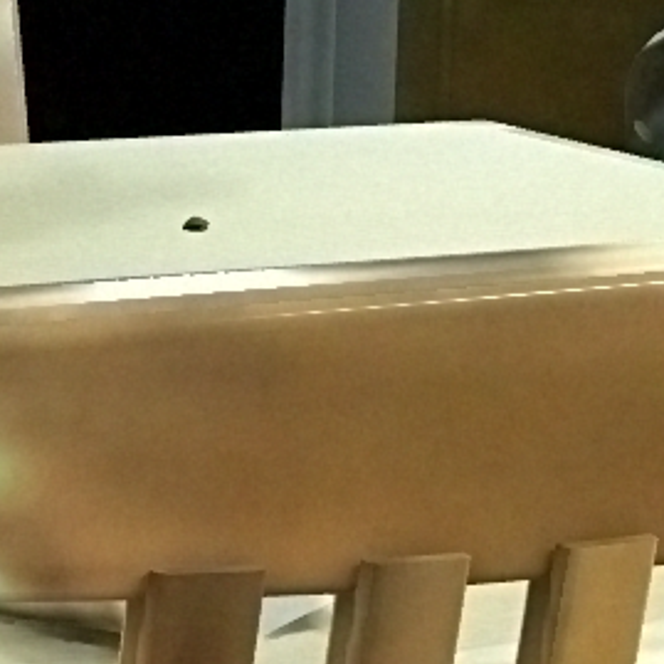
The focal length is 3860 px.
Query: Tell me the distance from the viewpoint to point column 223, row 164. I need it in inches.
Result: roughly 62.8 inches
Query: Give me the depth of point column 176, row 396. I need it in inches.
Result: roughly 28.5 inches
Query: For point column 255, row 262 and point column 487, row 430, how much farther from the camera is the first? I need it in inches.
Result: roughly 24.3 inches
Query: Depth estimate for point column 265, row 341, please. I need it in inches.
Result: roughly 28.6 inches
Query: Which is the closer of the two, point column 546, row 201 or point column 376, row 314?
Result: point column 376, row 314
